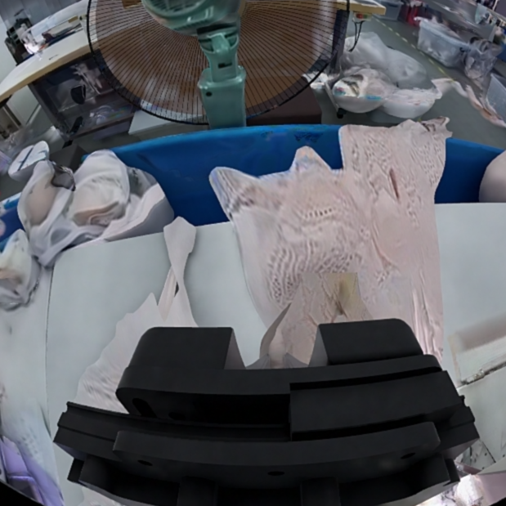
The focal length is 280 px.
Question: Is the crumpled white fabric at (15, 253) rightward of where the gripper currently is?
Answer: No.

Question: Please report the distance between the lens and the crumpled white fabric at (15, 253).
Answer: Roughly 10.4 inches from the viewpoint.

